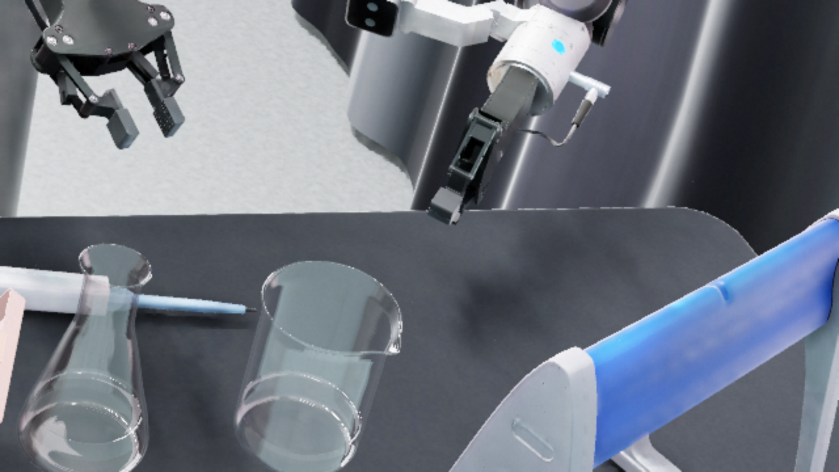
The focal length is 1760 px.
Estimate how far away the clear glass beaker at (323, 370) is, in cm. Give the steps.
Actual size ≈ 8.6 cm
Edges: (250, 354), (378, 383)
Size in the image = sqrt((378 - 250)^2 + (383 - 354)^2) = 131 px
Distance from the camera = focal length * actual size / size in the image = 1760 * 8.6 / 131 = 115.5 cm
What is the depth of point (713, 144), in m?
1.933
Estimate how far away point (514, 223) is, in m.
1.492
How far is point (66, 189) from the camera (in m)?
2.622
